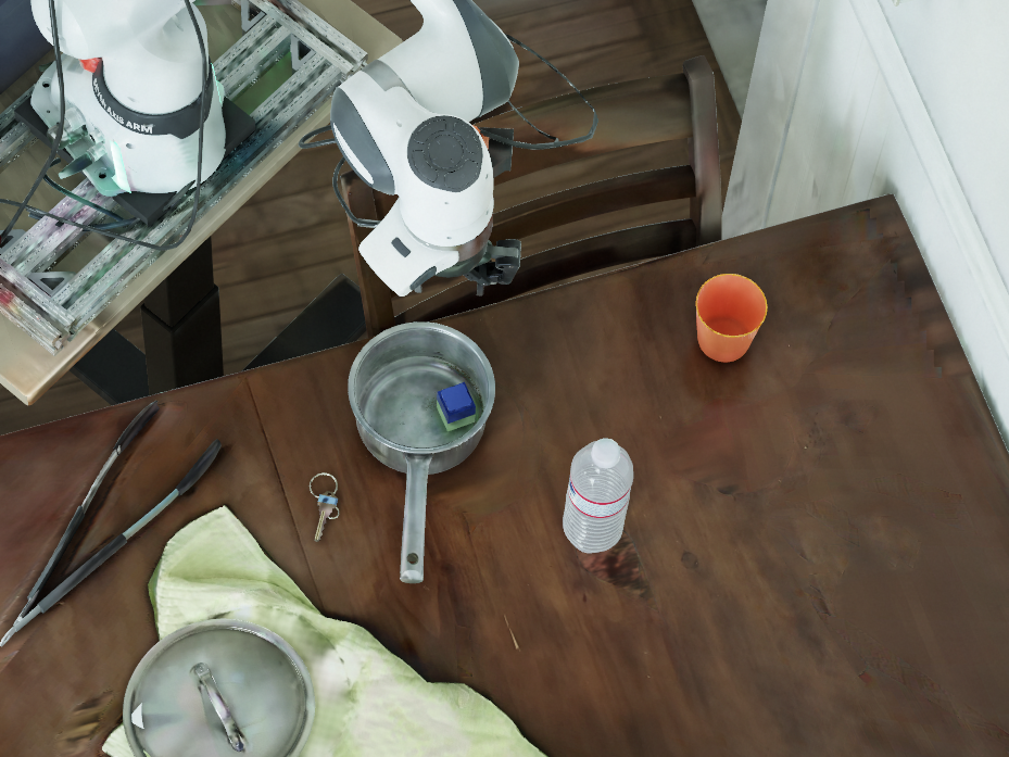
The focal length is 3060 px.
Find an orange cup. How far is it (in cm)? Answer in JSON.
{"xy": [730, 323], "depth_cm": 336.5}
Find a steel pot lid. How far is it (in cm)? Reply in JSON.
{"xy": [260, 685], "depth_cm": 312.0}
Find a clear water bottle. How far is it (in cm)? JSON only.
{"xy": [587, 506], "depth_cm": 312.4}
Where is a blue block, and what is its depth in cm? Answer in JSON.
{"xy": [451, 404], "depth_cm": 324.8}
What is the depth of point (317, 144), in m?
2.956
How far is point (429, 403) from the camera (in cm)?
329.5
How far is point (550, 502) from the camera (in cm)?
325.4
